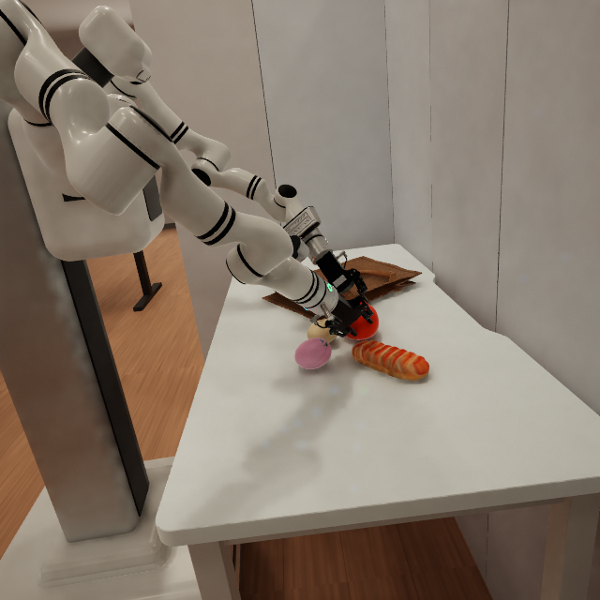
The pink fruit seen at (x=310, y=348) is approximately 66 millimetres in width.
From one end to the other, the orange brown ridged bread seen at (x=403, y=363) is roughly 148 millimetres.
The distance from the orange brown ridged bread seen at (x=403, y=363) to the pink fruit seen at (x=310, y=348) is 165 millimetres.
